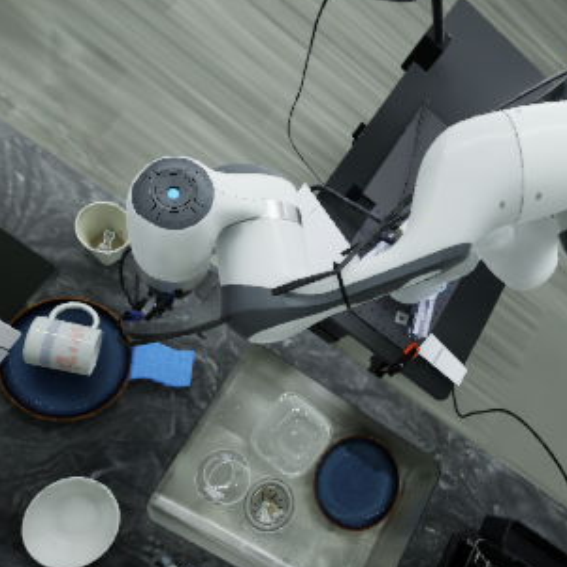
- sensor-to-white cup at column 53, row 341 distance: 0.78 metres
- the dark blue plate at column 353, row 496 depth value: 1.14 metres
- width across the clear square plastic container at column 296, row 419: 0.16 metres
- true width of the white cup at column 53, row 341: 0.12 metres
